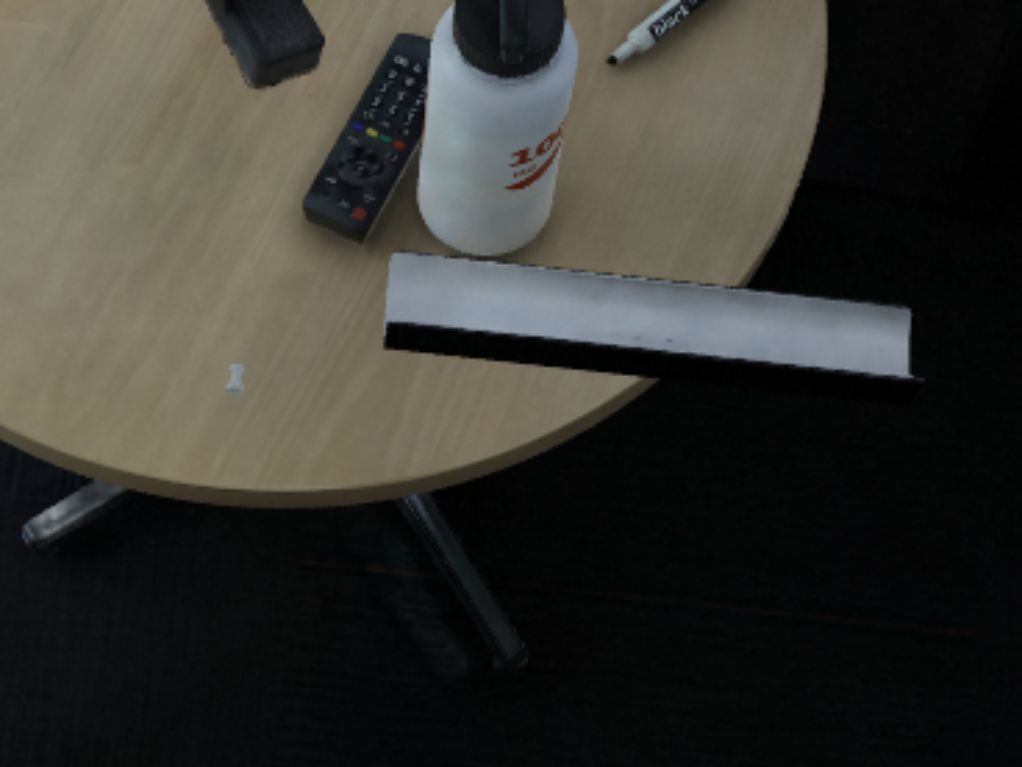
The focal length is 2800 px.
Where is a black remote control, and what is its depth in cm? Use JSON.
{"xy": [401, 90], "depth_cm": 191.7}
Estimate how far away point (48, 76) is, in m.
1.956
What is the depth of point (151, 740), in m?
2.419
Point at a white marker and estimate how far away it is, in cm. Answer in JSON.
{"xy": [667, 20], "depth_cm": 194.8}
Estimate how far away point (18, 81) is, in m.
1.955
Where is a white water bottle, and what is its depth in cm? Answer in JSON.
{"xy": [467, 201], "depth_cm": 181.8}
